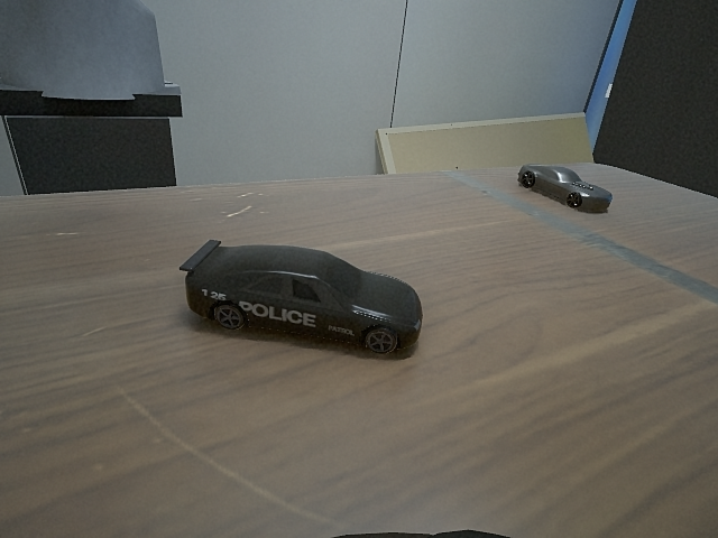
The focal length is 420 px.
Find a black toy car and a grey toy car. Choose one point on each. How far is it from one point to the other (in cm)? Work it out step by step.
Black toy car: pixel (310, 293), depth ≈ 14.0 cm
Grey toy car: pixel (577, 191), depth ≈ 30.5 cm
Gap across the image ≈ 18.5 cm
Depth gap = 30.5 − 14.0 = 16.5 cm
Total distance = √(gap across the image² + depth gap²) = √(18.5² + 16.5²) = 24.8 cm
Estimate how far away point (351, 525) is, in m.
0.092
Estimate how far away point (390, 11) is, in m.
1.095
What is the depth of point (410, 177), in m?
0.339
